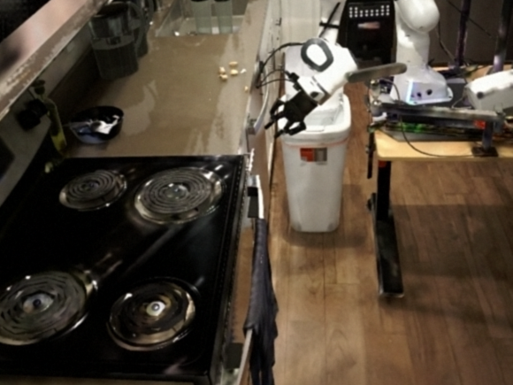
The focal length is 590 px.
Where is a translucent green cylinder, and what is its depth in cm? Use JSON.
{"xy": [201, 5], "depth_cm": 292.9}
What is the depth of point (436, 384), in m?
2.050
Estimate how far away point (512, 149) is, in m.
1.946
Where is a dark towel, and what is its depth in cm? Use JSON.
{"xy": [258, 318], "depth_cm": 126.2}
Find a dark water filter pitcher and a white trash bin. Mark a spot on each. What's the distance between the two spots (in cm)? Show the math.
Dark water filter pitcher: pixel (115, 33), depth: about 214.3 cm
White trash bin: pixel (323, 189), depth: about 263.6 cm
Difference across the image: about 102.5 cm
Depth difference = 263.6 - 214.3 = 49.3 cm
Total distance = sqrt(difference across the image^2 + depth difference^2) = sqrt(102.5^2 + 49.3^2) = 113.7 cm
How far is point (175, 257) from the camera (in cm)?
135.6
